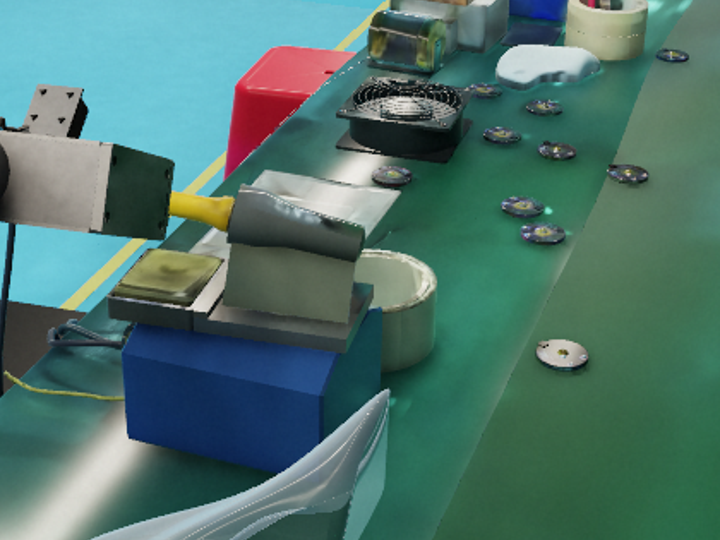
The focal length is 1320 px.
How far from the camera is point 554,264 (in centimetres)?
114.7

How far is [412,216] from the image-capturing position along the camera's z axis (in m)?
1.226

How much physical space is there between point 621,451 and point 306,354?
0.758ft

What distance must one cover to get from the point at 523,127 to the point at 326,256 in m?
0.604

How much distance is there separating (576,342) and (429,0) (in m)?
0.705

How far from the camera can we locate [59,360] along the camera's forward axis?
39.26 inches

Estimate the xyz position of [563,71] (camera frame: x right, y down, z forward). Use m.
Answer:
(0.238, -0.233, 1.546)

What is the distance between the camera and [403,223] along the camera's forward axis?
121.3 cm

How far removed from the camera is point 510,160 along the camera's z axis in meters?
1.346

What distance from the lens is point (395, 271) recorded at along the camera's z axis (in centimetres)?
104.7

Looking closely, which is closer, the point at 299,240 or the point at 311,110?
the point at 299,240

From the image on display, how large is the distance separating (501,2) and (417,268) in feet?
2.364

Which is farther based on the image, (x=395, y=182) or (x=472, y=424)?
(x=395, y=182)

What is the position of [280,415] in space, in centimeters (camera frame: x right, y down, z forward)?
(-5.1, 9.3, 85.3)

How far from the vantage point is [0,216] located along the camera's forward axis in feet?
2.079

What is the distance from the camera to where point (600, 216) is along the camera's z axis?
48.57 inches

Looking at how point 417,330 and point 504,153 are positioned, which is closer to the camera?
point 417,330
